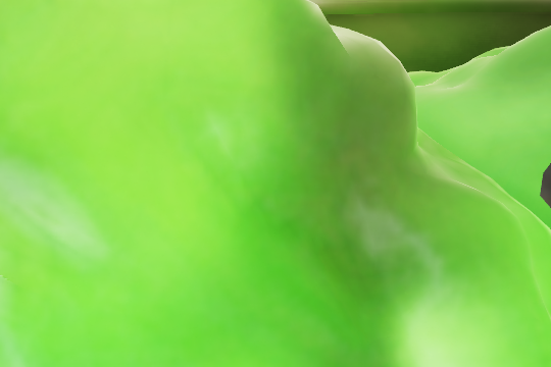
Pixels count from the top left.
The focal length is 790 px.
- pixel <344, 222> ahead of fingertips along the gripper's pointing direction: 13 millimetres
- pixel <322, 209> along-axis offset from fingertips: 12 millimetres
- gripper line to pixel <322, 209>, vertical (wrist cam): down 24 millimetres
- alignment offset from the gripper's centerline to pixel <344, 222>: right 21 millimetres, down 27 millimetres
